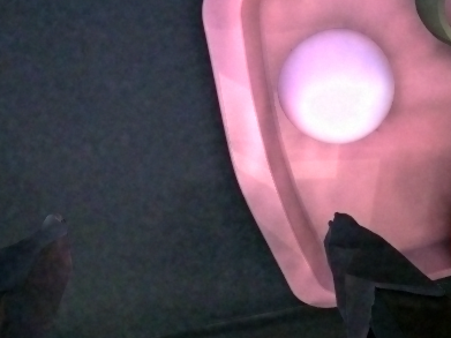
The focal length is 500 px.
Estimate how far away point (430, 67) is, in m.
0.181
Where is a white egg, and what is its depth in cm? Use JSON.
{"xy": [358, 83], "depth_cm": 15.3}
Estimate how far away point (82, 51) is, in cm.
16.9
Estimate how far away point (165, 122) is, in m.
0.184
